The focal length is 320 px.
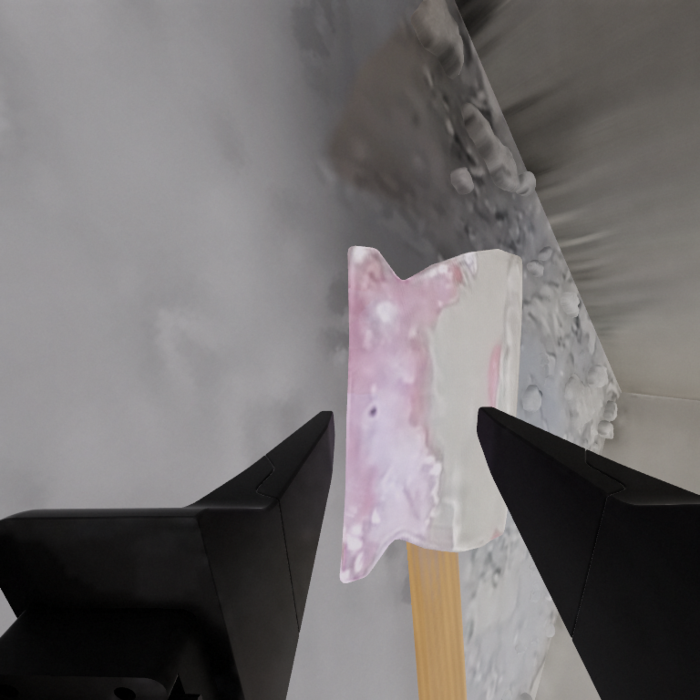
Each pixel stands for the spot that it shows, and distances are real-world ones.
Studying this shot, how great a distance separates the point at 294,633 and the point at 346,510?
0.195 feet

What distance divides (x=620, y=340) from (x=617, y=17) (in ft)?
0.955

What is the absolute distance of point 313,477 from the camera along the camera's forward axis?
3.17 inches

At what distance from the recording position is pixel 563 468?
0.066m

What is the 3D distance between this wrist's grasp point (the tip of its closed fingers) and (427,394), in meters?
0.044

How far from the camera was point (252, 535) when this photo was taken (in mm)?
50

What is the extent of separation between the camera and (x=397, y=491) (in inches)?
5.60

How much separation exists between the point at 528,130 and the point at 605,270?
148 mm

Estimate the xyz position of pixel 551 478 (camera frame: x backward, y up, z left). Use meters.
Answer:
(-0.070, -0.028, -0.044)

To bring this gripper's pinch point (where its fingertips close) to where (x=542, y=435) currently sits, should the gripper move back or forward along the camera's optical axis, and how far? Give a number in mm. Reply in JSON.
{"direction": "back", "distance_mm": 29}

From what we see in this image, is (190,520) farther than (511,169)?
No

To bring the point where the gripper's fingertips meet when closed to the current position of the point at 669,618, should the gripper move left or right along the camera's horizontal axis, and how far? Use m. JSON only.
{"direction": "right", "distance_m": 0.028}

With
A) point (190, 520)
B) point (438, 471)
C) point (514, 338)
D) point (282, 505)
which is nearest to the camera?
point (190, 520)

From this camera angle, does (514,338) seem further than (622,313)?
No

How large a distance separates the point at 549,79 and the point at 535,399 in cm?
22.9

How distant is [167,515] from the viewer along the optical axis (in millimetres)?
37

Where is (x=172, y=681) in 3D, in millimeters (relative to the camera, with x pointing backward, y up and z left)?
(-37, -38, 20)

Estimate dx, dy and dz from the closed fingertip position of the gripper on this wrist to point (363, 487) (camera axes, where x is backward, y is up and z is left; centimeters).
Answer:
(-2.1, -3.1, 1.3)

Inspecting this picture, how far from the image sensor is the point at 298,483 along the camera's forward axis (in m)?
0.070

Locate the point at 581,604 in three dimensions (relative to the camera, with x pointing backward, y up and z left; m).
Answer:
(-0.064, -0.051, -0.046)

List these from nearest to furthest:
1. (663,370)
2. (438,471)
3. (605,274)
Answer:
(438,471) → (605,274) → (663,370)

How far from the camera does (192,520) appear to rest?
37 mm

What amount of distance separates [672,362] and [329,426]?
42.7 centimetres

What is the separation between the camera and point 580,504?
0.062 m

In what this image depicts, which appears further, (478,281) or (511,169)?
(511,169)

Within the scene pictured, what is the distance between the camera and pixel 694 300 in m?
0.278

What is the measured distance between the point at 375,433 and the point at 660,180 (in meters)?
0.270
